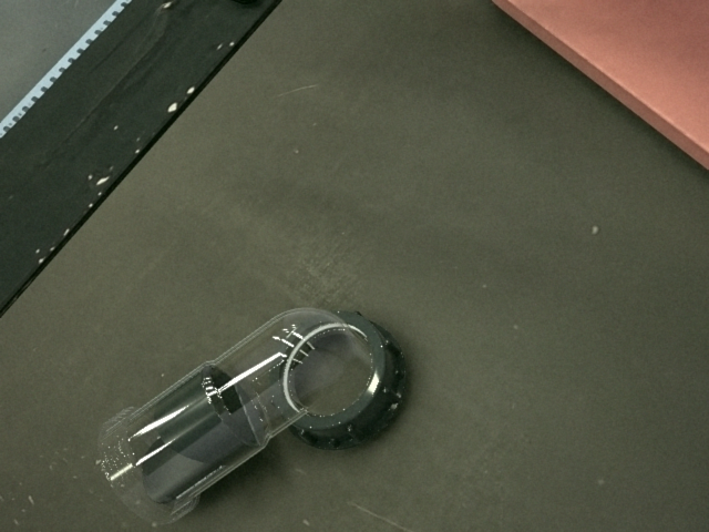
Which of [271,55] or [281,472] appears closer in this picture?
[281,472]

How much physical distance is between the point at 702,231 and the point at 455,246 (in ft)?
0.39

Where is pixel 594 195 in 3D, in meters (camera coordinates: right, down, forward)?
(0.122, -0.036, 0.405)

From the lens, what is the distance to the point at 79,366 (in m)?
0.46

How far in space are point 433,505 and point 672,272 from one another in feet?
0.51

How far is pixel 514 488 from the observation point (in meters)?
0.35

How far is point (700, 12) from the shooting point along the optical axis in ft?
1.33

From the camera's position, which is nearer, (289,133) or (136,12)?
(289,133)

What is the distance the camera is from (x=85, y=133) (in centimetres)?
55.7

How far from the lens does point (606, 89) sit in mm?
416

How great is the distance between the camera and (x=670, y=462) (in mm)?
330

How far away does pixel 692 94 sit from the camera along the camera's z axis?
0.38m

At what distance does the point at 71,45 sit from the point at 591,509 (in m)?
0.50

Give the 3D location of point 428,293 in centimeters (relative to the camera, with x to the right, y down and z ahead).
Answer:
(3.8, 1.4, 40.8)

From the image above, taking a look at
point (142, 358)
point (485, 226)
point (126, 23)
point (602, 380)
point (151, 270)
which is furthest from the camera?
point (126, 23)

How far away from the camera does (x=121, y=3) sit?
613mm

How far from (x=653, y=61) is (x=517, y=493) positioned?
0.733ft

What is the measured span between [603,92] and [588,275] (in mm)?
114

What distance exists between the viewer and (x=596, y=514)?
12.98 inches

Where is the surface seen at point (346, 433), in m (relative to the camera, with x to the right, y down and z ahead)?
(-0.004, 0.078, 0.372)

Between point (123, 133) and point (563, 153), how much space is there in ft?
0.97

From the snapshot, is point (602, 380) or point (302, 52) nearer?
point (602, 380)

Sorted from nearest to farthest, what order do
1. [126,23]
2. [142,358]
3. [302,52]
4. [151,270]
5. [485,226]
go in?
[485,226] < [142,358] < [151,270] < [302,52] < [126,23]
